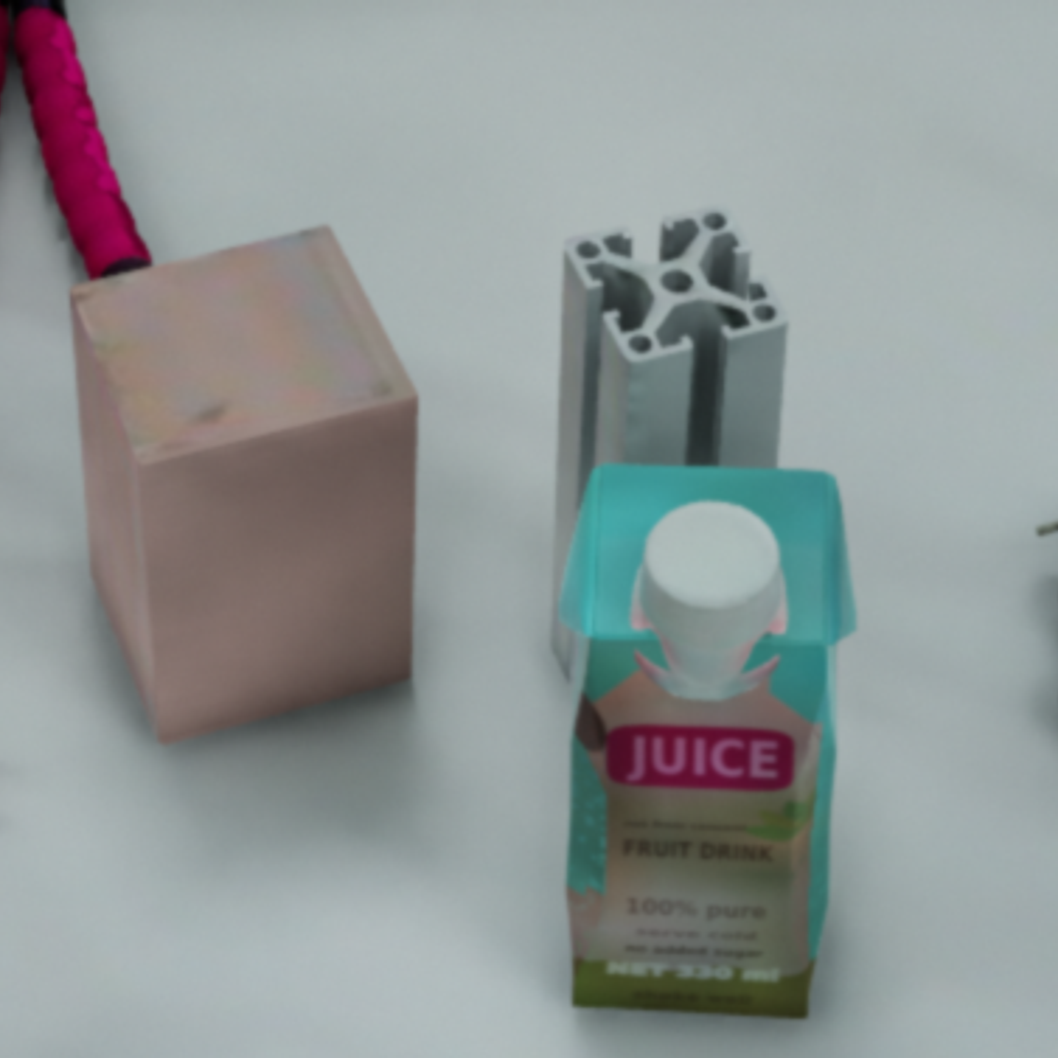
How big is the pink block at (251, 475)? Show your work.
Physical size: about 11.4 cm
Edges: (199, 255), (306, 706)
Size in the image = sqrt((306 - 199)^2 + (706 - 255)^2) = 464 px
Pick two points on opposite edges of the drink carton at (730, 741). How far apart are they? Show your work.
Physical size: about 5.6 cm
Edges: (570, 736), (835, 745)
Size in the image = sqrt((835 - 570)^2 + (745 - 736)^2) = 265 px
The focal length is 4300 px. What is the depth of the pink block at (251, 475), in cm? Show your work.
Distance from the camera = focal length * physical size / size in the image = 4300 * 11.4 / 464 = 105.6 cm
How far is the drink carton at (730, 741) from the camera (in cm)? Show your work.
Distance from the camera = focal length * physical size / size in the image = 4300 * 5.6 / 265 = 90.9 cm
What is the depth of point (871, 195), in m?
1.143
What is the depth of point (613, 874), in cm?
92.7
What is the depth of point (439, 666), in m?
1.035
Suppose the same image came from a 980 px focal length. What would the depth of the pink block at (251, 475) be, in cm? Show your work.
Distance from the camera = focal length * physical size / size in the image = 980 * 11.4 / 464 = 24.1 cm
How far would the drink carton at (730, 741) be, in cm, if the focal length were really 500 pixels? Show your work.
Distance from the camera = focal length * physical size / size in the image = 500 * 5.6 / 265 = 10.6 cm
